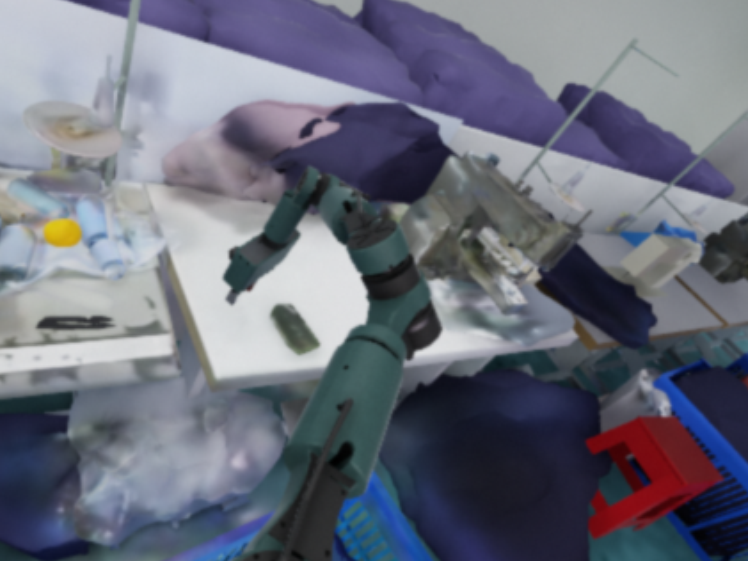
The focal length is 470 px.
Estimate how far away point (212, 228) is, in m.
1.106
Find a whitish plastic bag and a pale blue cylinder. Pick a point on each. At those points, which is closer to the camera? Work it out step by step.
Whitish plastic bag: pixel (160, 451), depth ≈ 117.0 cm
Pale blue cylinder: pixel (9, 244), depth ≈ 81.3 cm
Depths: 81.3 < 117.0
Answer: pale blue cylinder
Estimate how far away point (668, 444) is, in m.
1.895
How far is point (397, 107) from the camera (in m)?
1.275
